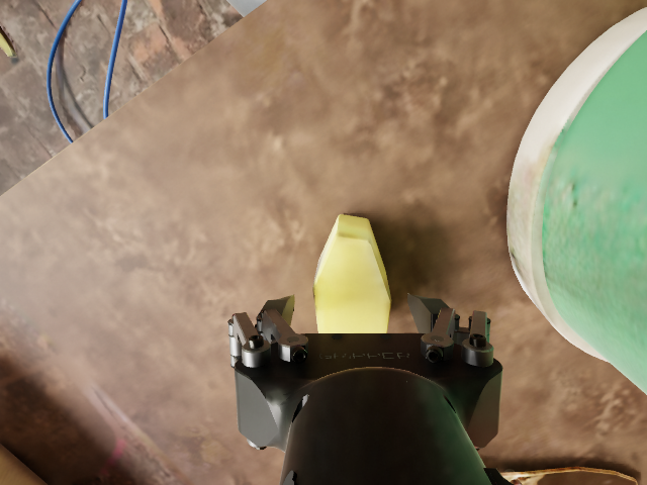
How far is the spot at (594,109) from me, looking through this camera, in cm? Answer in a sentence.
From the viewpoint of this photo, the spot at (594,109) is 17.9 cm away.

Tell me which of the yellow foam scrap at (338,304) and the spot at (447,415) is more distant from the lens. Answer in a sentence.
Measured from the camera, the farther of the yellow foam scrap at (338,304) and the spot at (447,415) is the yellow foam scrap at (338,304).

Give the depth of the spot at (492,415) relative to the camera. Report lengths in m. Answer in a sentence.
The spot at (492,415) has a depth from the camera of 0.109 m.

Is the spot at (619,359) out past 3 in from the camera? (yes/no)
yes

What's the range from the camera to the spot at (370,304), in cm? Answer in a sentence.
The spot at (370,304) lies at roughly 21.6 cm from the camera.

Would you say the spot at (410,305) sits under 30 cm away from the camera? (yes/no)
yes

